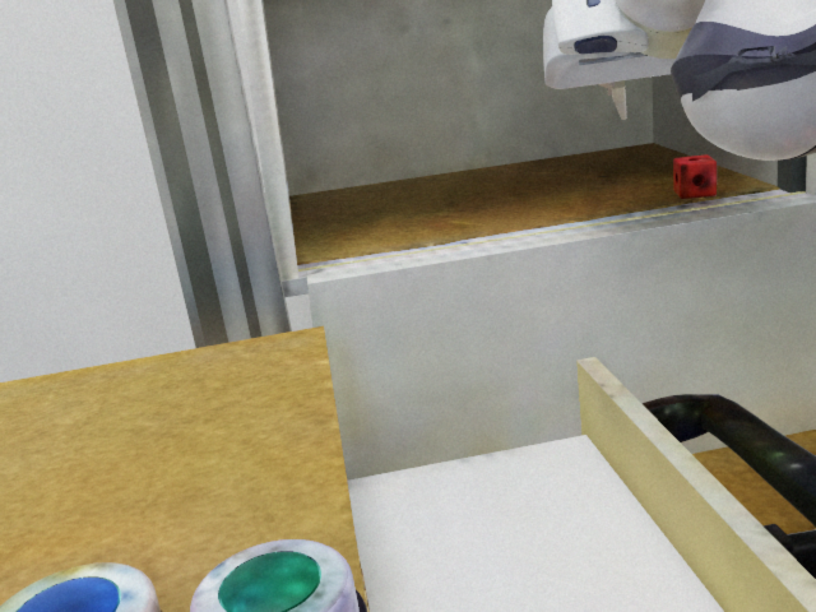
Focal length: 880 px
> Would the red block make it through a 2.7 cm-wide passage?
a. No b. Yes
a.
